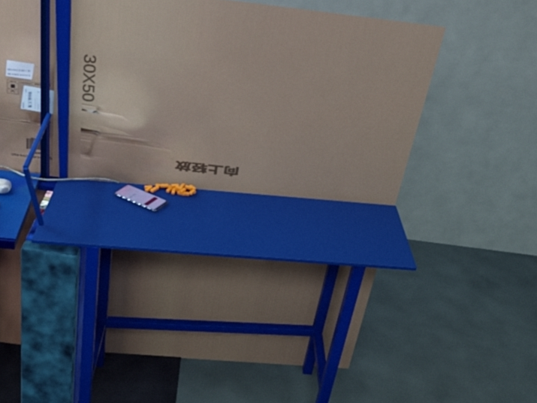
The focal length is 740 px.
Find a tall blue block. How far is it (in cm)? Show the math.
Position in the image: (46, 365)
Edges: (21, 335), (76, 338)
Apparent span = √((76 − 21)² + (338 − 335)²) = 55 px
Physical span ≈ 16.2 cm
Distance = focal length × physical span / apparent span = 740 × 16.2 / 55 = 218.0 cm
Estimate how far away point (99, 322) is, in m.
2.59
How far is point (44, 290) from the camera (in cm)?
212.9
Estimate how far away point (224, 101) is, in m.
2.29
